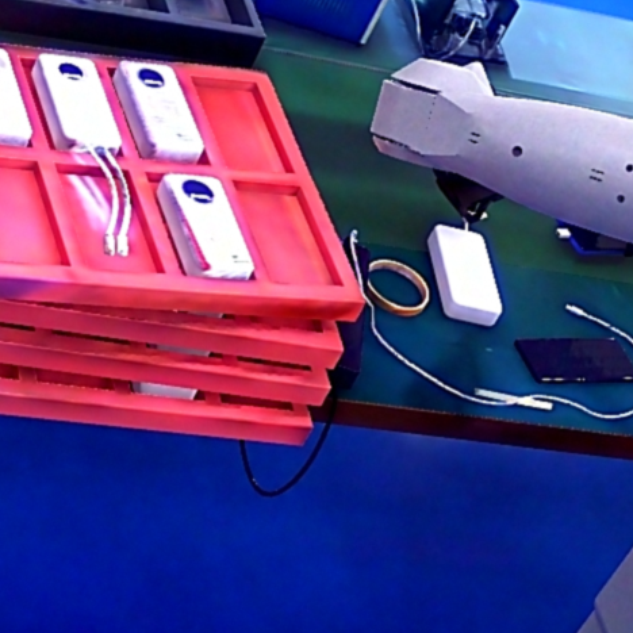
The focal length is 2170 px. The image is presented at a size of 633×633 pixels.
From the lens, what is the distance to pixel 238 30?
113.94 inches

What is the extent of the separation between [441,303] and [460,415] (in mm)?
197

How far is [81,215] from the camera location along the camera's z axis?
2.323 m

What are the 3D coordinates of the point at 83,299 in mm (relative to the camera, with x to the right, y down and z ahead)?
(-241, -17, 2239)

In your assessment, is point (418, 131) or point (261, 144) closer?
point (418, 131)

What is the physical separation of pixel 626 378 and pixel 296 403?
0.524m

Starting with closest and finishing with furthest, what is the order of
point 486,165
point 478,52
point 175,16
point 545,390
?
point 486,165, point 545,390, point 175,16, point 478,52

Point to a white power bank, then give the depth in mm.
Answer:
(196,222), 2343 mm

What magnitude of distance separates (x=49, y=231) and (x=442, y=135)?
0.432 m

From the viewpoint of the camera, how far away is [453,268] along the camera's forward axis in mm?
2742

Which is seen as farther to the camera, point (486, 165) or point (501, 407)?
point (501, 407)

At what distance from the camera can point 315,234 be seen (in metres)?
2.451

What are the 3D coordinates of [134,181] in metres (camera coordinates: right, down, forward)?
(-0.199, -0.148, 2.376)

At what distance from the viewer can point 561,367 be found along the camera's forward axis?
2.717 metres

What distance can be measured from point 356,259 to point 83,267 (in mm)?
479

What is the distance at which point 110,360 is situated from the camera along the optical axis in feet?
7.551

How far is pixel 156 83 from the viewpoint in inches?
98.48

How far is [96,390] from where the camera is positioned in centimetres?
232.2
